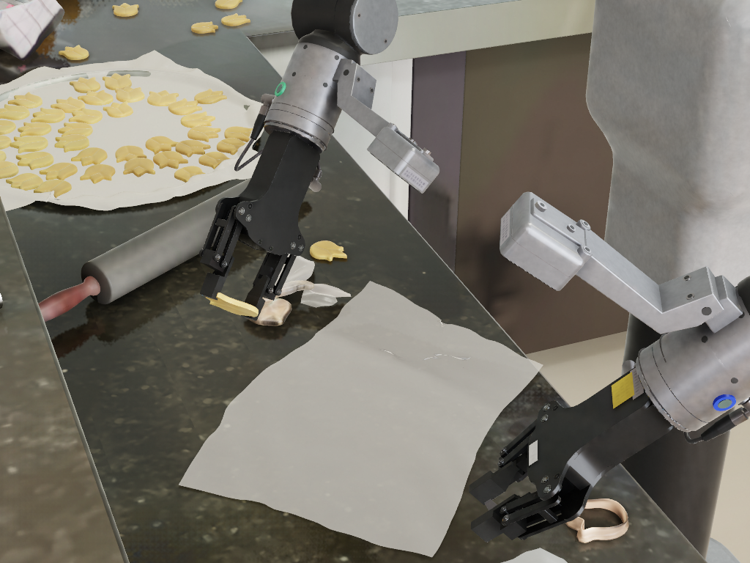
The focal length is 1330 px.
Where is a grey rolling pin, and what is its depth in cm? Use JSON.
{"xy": [146, 259], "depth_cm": 142.9}
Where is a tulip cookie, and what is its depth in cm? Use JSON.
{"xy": [253, 311], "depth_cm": 108.5}
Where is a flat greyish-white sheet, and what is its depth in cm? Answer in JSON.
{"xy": [384, 390], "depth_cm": 129.7}
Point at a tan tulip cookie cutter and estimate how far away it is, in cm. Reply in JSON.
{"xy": [576, 523], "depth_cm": 113.1}
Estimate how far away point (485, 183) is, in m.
2.476
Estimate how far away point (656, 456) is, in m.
1.482
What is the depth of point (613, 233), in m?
1.414
